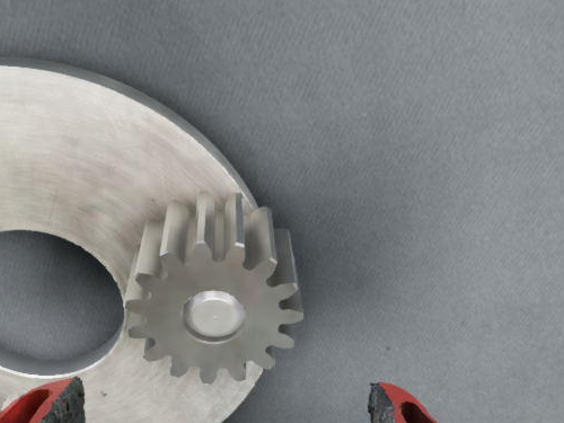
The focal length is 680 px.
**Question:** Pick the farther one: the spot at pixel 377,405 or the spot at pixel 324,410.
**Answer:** spot at pixel 324,410

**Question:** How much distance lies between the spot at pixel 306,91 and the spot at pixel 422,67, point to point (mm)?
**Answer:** 28

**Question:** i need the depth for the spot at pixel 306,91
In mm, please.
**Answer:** 169

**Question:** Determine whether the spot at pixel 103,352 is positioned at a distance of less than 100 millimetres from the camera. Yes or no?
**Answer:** no

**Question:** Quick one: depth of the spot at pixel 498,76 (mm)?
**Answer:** 171

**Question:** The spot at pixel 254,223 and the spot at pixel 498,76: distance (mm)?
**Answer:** 69

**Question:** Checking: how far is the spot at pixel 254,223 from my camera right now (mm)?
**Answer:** 169

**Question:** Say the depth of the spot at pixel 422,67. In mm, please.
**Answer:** 168

